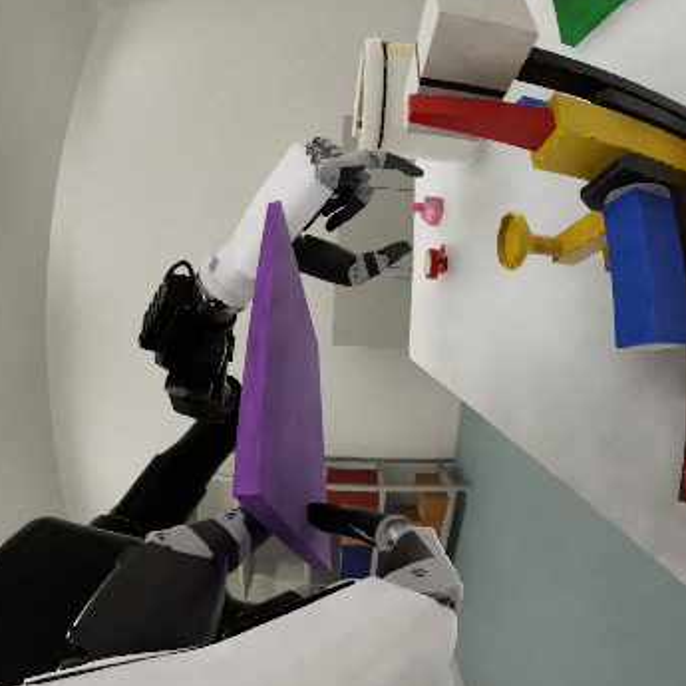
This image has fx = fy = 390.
Query: For the log: distance between the beam at (563, 128) and the board at (277, 438)? Answer in cm. Just the number.
Result: 11.2
Query: If you measured straight from the spot at pixel (458, 40) to the spot at pixel (579, 209) with a ruler, what would you get? Answer in cm. Just the number.
Result: 17.8
Query: How much more depth does the board at (277, 438) have than the beam at (563, 128)? Answer in cm. Just the number.
Result: 4.7
Query: From the spot at pixel (472, 366), how far is the spot at pixel (490, 305)? Answer in cm. Just the number.
Result: 7.3
Query: Estimate the distance between the camera and the spot at pixel (458, 40). Answer in cm. Just the number.
Result: 6.2
Query: I'm trying to tell which is farther from the camera, the spot at pixel (661, 458) or the spot at pixel (490, 305).
Result: spot at pixel (490, 305)
